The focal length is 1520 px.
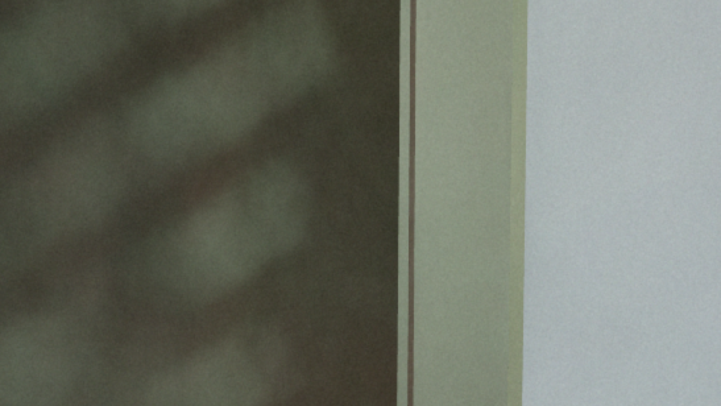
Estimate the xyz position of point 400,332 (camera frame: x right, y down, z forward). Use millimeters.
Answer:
(2, 6, 72)

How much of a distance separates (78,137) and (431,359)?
0.09m

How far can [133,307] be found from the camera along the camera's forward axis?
159mm

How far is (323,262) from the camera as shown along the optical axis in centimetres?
15.6

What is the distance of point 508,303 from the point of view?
0.07 meters

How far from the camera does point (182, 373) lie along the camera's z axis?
0.520 ft

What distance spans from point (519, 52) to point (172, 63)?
90 millimetres

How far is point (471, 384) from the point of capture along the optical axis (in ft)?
0.23

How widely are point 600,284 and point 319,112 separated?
0.03 m

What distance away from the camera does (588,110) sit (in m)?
0.15

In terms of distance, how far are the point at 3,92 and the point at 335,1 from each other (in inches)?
1.40

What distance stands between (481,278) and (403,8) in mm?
13

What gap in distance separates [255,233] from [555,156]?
0.03m

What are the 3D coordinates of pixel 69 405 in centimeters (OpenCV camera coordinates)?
(-3.0, 2.1, 16.0)

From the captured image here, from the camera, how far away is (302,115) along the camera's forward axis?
15.5 cm

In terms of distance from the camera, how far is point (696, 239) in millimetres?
154

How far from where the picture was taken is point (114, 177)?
0.518 feet

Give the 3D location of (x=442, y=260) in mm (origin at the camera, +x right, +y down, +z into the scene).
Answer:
(4, 3, 71)
